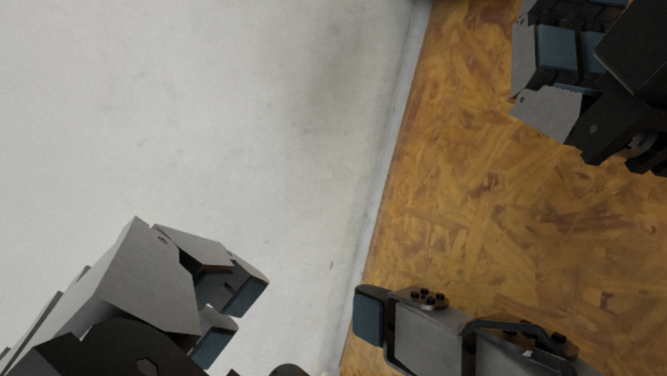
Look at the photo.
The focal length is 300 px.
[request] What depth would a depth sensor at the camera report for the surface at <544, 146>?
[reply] It's 13.2 inches away.
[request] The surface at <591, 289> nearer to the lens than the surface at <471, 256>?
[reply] Yes.
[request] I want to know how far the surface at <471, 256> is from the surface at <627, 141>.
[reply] Estimated: 11.8 inches.
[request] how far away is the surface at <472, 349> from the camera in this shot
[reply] Close to 4.5 inches.
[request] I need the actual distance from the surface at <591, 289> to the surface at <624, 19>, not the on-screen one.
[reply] About 11.3 inches apart.
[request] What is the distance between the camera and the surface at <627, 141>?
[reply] Estimated at 5.1 inches.
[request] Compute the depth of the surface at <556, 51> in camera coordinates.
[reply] 7.3 inches or so.
